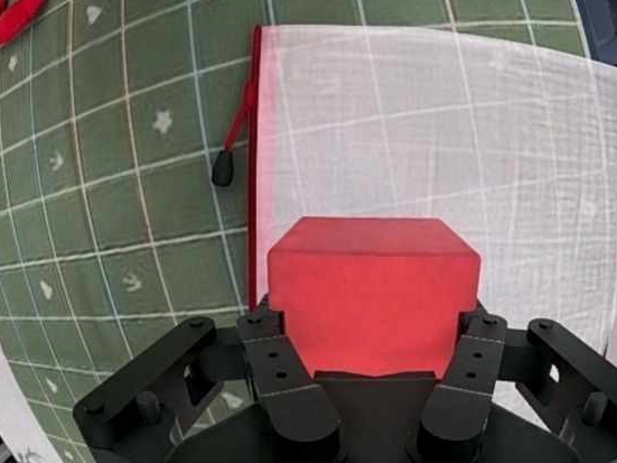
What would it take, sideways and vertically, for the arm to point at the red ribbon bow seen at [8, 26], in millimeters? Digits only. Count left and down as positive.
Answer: [286, -184]
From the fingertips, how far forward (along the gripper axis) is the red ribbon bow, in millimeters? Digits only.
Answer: 35
